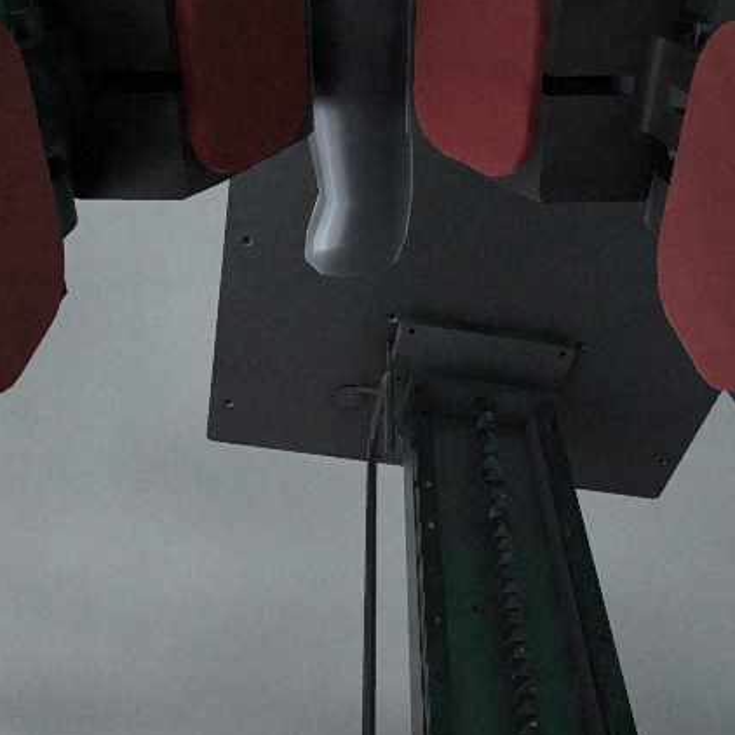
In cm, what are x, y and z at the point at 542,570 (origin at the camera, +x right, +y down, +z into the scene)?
(14.0, 16.1, 65.4)

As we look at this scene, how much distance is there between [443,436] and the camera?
2.456ft

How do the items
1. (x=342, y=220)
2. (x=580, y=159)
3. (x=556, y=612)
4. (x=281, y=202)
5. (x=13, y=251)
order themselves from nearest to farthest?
(x=13, y=251) → (x=580, y=159) → (x=342, y=220) → (x=556, y=612) → (x=281, y=202)

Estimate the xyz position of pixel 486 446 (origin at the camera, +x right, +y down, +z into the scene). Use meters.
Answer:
(0.104, 0.068, 0.702)

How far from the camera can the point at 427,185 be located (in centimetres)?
66.8

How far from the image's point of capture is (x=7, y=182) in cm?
8.0

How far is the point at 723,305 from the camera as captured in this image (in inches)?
3.10

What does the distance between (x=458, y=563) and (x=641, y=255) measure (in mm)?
315

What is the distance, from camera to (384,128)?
163 mm

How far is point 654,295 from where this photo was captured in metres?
0.739

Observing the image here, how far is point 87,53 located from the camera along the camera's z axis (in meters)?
0.113

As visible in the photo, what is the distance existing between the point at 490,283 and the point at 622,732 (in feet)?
1.228

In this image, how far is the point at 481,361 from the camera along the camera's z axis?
0.774 metres

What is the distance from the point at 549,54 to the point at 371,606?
587 mm

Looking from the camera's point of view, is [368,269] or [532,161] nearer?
[532,161]

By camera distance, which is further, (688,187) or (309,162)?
(309,162)

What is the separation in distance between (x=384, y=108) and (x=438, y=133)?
2.7 centimetres

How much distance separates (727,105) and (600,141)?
45 mm

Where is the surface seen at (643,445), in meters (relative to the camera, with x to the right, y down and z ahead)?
(0.298, 0.083, 0.867)

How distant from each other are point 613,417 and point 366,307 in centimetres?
29.4

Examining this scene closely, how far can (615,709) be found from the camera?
0.535 m

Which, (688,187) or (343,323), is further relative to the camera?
(343,323)

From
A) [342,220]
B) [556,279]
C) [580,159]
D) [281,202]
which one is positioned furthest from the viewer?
[556,279]
